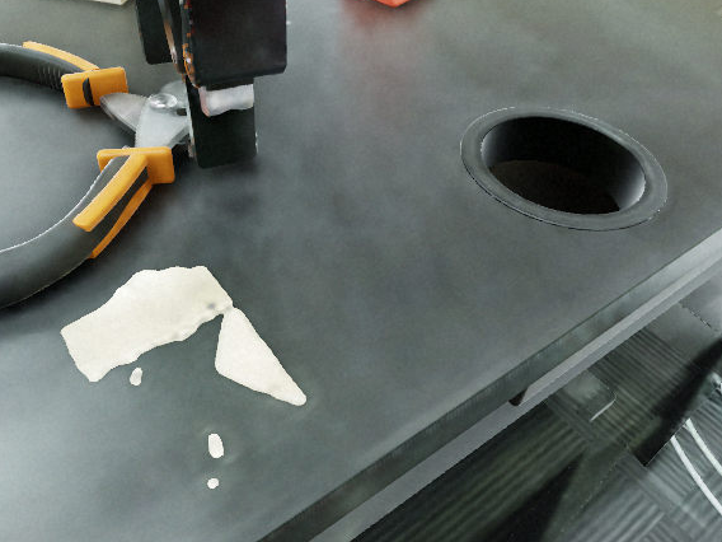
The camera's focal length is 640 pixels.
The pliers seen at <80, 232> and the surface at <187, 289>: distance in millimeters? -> Around 37 millimeters, point to point.
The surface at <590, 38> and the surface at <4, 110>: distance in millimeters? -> Around 304 millimeters, point to point.
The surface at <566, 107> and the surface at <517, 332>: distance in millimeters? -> Around 151 millimeters, point to point.
